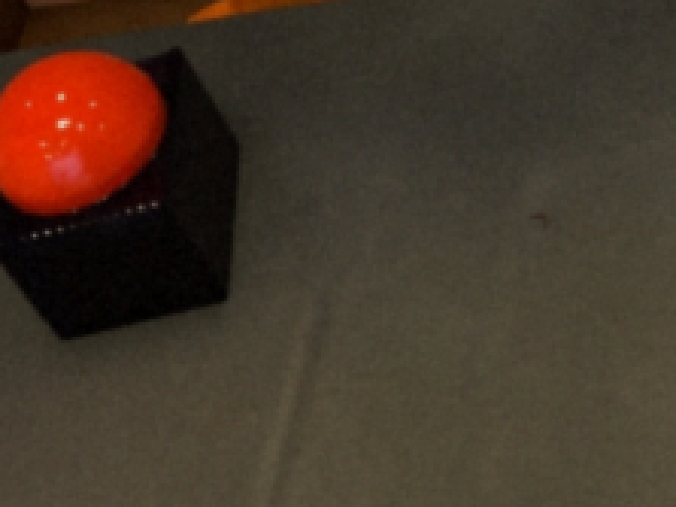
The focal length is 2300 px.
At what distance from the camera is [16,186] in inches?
42.81

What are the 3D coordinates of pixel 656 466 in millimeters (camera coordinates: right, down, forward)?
(133, 89, 956)

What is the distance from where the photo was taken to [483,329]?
1.04m

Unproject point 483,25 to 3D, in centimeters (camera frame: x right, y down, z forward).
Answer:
(7.4, -11.6, 117.5)

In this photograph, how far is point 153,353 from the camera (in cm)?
111.5

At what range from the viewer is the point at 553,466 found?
97.7 centimetres

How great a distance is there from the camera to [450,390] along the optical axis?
102.7 cm

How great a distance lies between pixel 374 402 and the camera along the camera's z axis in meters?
1.04

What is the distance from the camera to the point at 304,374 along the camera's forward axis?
1.07 m

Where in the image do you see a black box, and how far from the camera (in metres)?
[131,207], 1.073 metres

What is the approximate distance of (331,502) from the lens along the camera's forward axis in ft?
3.32

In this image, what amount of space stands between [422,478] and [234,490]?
0.301ft
